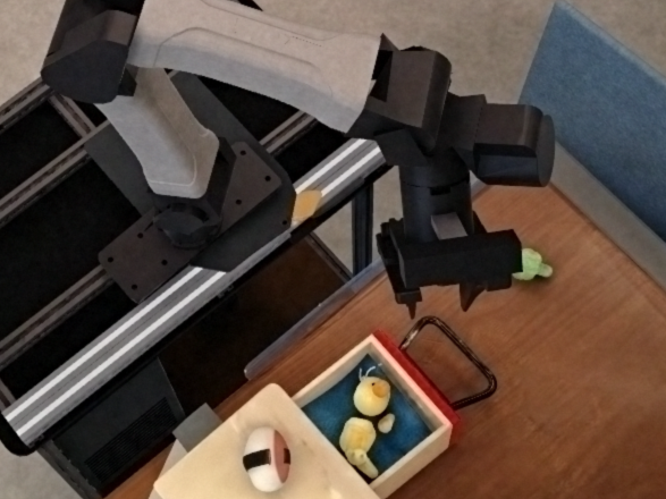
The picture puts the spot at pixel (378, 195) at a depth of 2.16 meters.
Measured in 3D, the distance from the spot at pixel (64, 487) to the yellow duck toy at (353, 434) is 0.86 meters.
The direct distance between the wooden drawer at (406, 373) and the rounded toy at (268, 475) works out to 0.17 meters.
